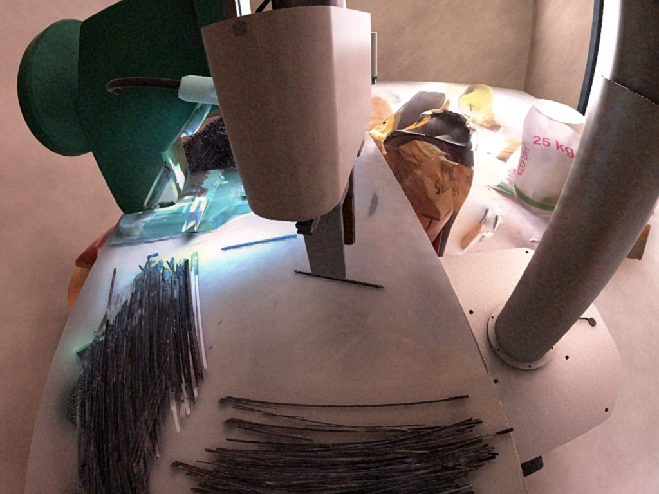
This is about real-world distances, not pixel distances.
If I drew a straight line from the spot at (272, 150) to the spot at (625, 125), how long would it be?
399 mm
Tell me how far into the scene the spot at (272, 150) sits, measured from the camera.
99 mm
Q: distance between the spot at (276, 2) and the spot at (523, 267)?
882 mm
